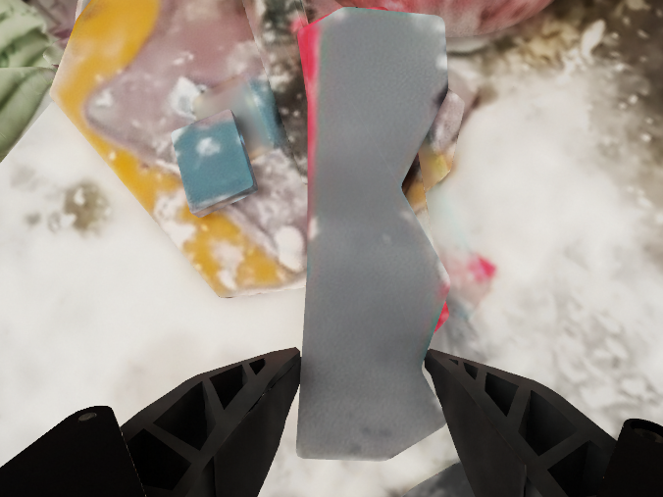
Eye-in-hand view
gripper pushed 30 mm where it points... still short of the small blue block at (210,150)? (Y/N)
Y
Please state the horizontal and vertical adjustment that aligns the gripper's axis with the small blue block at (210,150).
Shift 7.0 cm to the left and 7.8 cm up.
